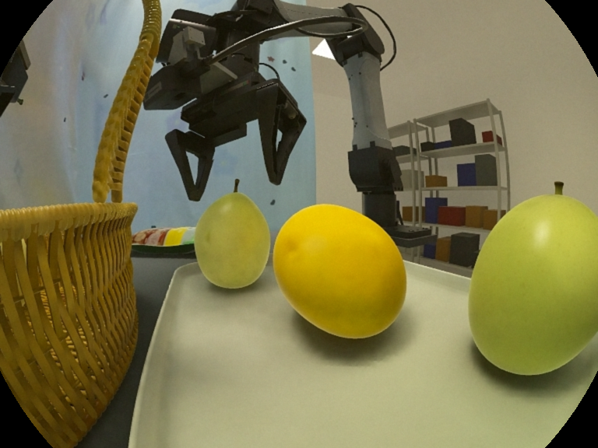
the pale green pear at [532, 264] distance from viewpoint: 45 millimeters.
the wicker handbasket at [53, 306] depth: 36 millimeters.
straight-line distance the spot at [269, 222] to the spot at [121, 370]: 552 millimeters.
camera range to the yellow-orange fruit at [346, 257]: 95 millimeters.
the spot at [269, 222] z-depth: 616 millimeters.
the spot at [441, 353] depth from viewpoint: 85 millimeters.
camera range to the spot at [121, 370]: 69 millimeters.
